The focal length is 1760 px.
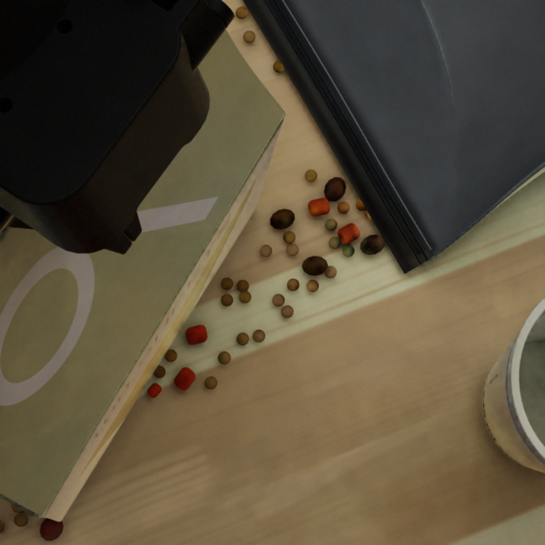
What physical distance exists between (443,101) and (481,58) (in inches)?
0.99

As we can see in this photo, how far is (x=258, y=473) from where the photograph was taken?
726 millimetres

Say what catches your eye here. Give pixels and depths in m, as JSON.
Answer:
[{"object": "red sweet", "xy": [194, 335], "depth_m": 0.727}, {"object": "coffee bean", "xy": [311, 265], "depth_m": 0.735}]

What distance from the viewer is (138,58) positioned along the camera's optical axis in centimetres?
34.7

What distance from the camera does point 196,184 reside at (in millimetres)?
561

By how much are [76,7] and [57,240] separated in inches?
1.89

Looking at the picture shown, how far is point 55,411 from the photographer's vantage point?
0.55m

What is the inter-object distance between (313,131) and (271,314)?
0.08 meters

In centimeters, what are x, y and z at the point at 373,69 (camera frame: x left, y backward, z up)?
(-4.3, -74.8, 8.6)

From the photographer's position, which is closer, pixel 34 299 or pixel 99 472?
pixel 34 299

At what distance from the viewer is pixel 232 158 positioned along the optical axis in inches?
22.58

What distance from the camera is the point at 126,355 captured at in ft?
1.86

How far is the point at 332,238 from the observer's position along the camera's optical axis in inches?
29.14

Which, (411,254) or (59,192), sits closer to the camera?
(59,192)

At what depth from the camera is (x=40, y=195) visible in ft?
1.12

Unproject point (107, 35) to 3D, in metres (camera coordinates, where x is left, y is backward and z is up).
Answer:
(0.033, -0.349, 0.047)

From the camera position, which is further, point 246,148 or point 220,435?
point 220,435

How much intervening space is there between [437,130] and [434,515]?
162 mm
